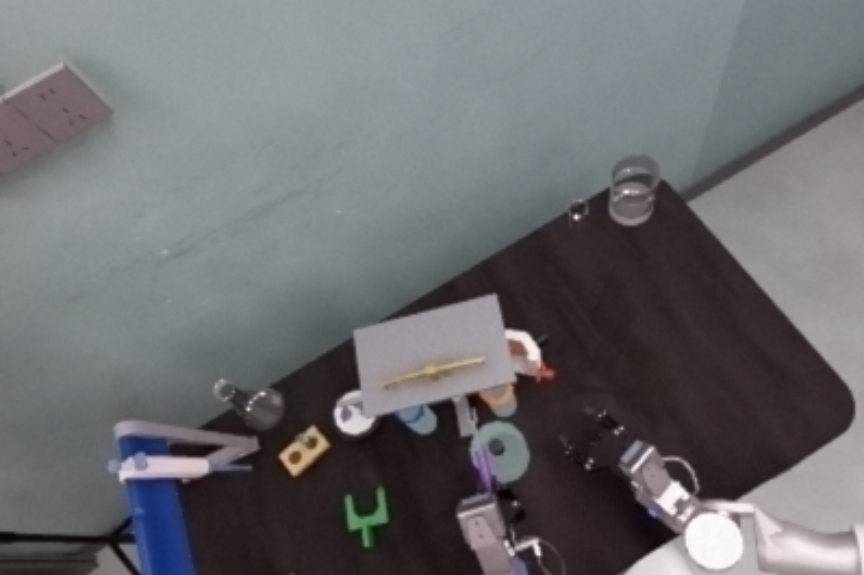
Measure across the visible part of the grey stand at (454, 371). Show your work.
Actual size: about 31.8 cm
Endpoints: (336, 402), (538, 350)
Size in pixels = sqrt((538 - 336)^2 + (402 - 350)^2) = 209 px
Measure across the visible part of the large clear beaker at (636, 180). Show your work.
Actual size: about 13.5 cm
Endpoints: (636, 151), (636, 225)
Size in pixels = 225 - 151 = 74 px
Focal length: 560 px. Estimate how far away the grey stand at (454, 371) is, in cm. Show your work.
Depth = focal length * actual size / size in pixels = 560 * 31.8 / 209 = 85.2 cm
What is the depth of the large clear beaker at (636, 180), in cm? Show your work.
Depth = focal length * actual size / size in pixels = 560 * 13.5 / 74 = 102.2 cm
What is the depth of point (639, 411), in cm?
99.3
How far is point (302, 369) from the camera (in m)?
1.120
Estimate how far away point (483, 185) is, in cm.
132.2
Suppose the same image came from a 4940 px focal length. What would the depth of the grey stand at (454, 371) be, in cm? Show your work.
Depth = focal length * actual size / size in pixels = 4940 * 31.8 / 209 = 751.6 cm
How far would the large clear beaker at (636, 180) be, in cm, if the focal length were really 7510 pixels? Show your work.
Depth = focal length * actual size / size in pixels = 7510 * 13.5 / 74 = 1370.1 cm
